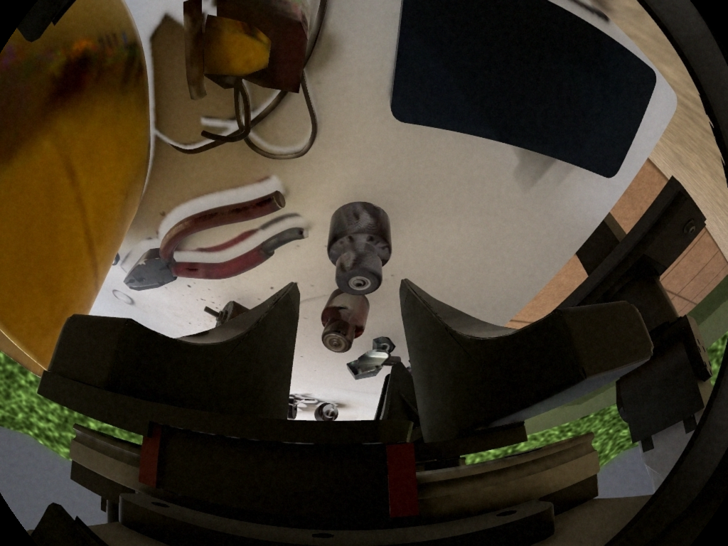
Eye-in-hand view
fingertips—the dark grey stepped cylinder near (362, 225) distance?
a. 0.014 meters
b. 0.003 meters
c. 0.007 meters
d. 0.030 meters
d. 0.030 meters

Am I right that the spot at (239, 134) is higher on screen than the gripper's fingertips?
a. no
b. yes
b. yes

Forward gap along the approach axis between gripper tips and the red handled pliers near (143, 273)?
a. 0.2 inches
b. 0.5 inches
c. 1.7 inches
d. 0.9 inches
c. 1.7 inches

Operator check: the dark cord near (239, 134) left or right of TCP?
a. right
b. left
b. left

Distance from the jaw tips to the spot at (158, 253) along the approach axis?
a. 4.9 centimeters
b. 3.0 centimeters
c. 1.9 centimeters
a. 4.9 centimeters

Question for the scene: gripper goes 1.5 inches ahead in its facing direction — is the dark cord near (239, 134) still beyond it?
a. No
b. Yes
b. Yes

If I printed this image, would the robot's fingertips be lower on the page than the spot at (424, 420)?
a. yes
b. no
b. no

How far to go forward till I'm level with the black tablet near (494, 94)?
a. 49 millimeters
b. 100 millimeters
a. 49 millimeters

